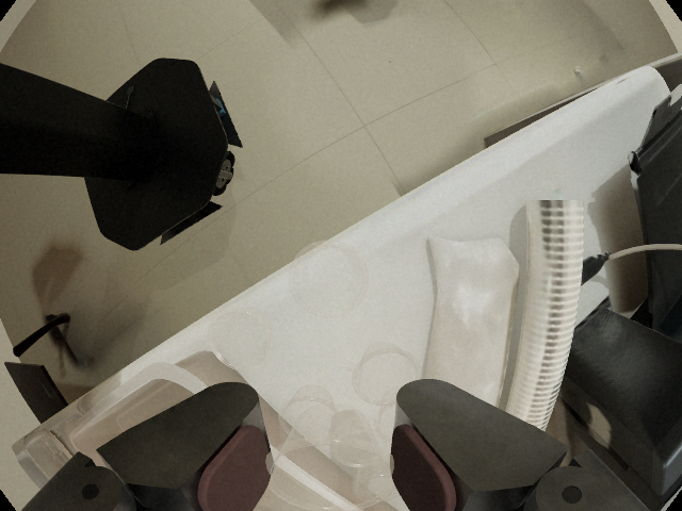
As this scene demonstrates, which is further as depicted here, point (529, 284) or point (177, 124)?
point (177, 124)

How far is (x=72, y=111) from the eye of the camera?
31.7cm

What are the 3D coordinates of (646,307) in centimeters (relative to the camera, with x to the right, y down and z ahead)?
(34.9, 5.9, 18.6)

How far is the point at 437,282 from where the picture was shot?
18.7 cm

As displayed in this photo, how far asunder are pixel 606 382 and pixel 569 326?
6.6cm

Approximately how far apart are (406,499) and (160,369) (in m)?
0.143

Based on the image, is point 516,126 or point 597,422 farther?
point 516,126

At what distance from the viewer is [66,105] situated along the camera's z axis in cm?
29.9

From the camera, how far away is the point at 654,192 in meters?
0.130

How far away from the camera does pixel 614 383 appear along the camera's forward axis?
0.127 meters

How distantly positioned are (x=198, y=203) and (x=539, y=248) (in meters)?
0.711

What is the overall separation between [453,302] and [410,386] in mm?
111

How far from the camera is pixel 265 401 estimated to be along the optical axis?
0.202m

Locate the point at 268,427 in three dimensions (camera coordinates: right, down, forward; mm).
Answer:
(-52, 122, 173)

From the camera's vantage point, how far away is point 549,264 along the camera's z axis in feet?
0.493

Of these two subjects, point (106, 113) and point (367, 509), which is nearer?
point (367, 509)

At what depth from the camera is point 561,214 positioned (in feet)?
0.460
